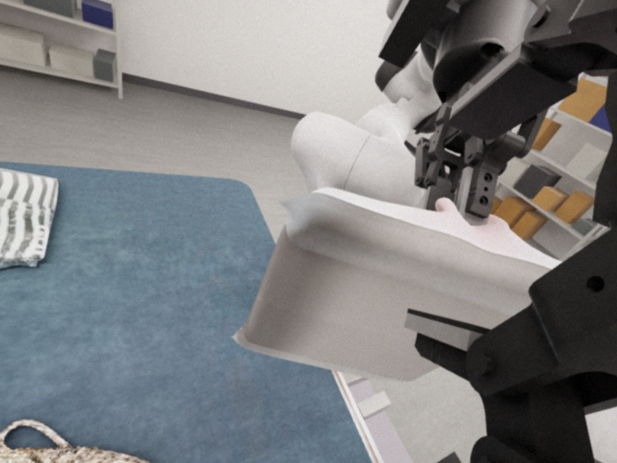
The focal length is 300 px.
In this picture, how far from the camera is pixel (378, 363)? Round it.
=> 0.32 m
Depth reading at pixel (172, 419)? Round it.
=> 0.47 m
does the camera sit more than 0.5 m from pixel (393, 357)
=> nope
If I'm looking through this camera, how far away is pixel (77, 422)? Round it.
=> 0.44 m
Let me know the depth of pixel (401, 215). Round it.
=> 0.16 m
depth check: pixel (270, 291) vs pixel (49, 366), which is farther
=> pixel (49, 366)
